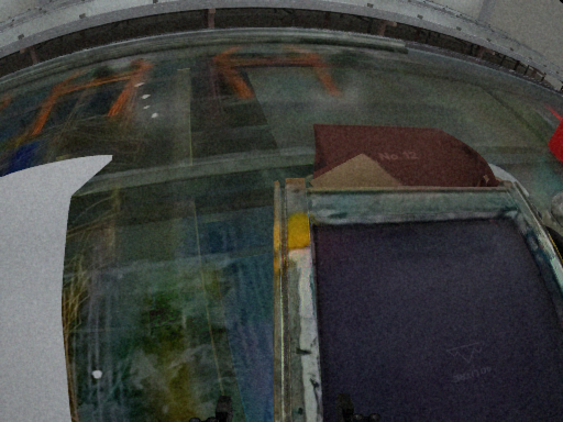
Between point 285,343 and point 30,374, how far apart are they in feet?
0.955

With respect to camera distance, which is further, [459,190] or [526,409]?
[459,190]

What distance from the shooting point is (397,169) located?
1.533ft

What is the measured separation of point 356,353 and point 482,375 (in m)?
0.141

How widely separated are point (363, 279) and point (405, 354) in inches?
3.67

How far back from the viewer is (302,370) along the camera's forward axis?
218mm

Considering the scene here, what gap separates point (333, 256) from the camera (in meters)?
0.322

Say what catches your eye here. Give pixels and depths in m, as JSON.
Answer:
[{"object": "reddish-brown sheet", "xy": [428, 153], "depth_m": 0.512}]

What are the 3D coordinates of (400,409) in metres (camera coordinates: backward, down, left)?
(-0.205, 0.179, -0.108)

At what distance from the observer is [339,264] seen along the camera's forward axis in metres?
0.315

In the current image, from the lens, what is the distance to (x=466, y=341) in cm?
24.1

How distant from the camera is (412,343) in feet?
0.814

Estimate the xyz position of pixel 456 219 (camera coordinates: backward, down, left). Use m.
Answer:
(-0.344, 0.011, -0.236)

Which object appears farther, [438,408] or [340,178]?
[340,178]

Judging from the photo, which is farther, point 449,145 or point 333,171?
point 449,145

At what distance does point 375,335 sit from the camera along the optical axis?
0.844ft

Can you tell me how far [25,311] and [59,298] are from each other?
58 millimetres

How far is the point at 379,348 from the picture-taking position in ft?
0.813
